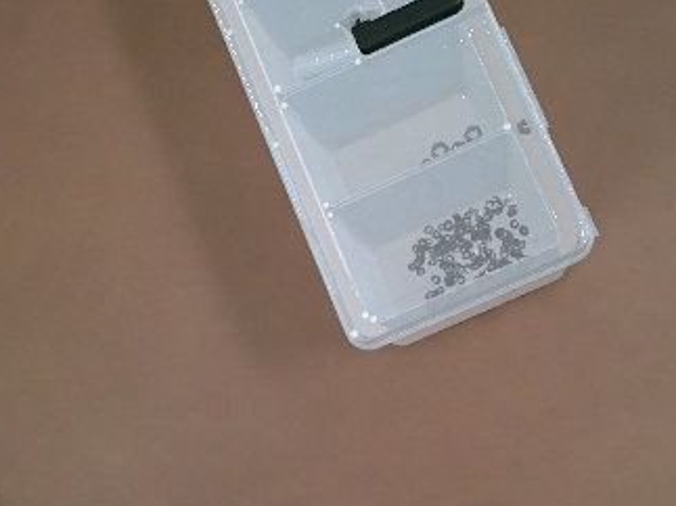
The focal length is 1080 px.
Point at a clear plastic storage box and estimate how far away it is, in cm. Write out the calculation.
Location: (402, 49)
Edge pixels: (269, 148), (512, 48)
Apparent size = sqrt((512 - 269)**2 + (148 - 48)**2) = 263 px
Actual size ~ 11.0 cm
Distance from the camera = focal length * actual size / apparent size = 1080 * 11.0 / 263 = 45.2 cm
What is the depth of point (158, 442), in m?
0.578
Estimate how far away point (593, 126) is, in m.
0.556
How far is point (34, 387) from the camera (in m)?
0.593
